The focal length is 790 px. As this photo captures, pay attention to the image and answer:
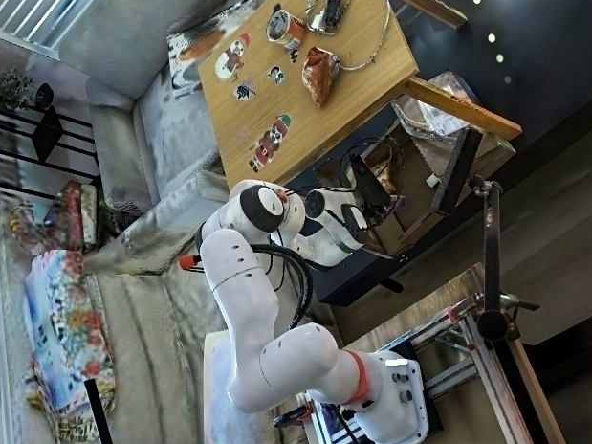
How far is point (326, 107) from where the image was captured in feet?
6.169

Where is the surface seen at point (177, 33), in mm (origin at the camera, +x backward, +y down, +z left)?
(-3140, -747, 469)

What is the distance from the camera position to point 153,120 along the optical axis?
341.6 centimetres

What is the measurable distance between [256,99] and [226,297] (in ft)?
2.348

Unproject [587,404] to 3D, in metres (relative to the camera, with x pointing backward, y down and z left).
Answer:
(-2.307, 0.531, -0.850)

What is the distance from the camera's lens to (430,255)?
278.8 centimetres

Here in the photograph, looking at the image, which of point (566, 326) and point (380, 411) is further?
point (566, 326)

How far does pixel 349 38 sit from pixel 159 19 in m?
1.562

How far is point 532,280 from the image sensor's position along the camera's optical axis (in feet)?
8.217

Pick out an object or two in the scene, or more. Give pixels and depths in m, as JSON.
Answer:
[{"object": "orange snack bag", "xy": [317, 73], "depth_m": 1.821}, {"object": "multicolored floral cloth", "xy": [76, 322], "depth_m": 2.913}, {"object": "black toy car", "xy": [335, 3], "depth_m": 1.898}]

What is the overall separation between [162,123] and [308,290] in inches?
76.33

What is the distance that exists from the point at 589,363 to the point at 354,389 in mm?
1049

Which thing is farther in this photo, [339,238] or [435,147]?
[435,147]

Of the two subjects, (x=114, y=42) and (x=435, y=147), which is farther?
(x=114, y=42)

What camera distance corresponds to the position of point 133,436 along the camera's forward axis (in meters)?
2.783

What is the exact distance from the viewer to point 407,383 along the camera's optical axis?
169.0 centimetres

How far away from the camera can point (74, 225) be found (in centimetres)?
326.4

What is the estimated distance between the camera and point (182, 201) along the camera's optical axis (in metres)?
2.912
